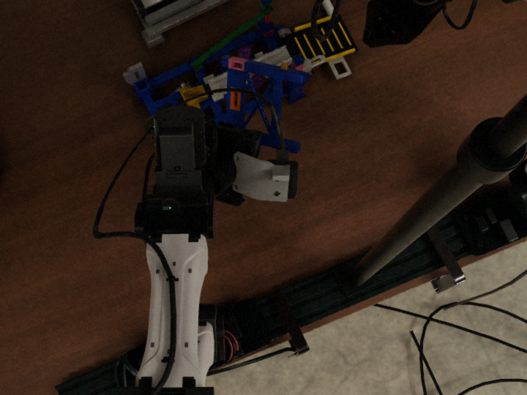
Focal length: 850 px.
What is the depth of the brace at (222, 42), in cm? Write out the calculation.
True size: about 14.3 cm
Endpoints: (192, 66), (271, 7)
Size in pixels = sqrt((271 - 192)^2 + (66 - 7)^2) = 99 px
Distance = focal length * true size / size in pixels = 850 * 14.3 / 99 = 122.8 cm
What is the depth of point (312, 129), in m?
1.239
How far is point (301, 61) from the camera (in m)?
1.121
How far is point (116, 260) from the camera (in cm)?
124.1
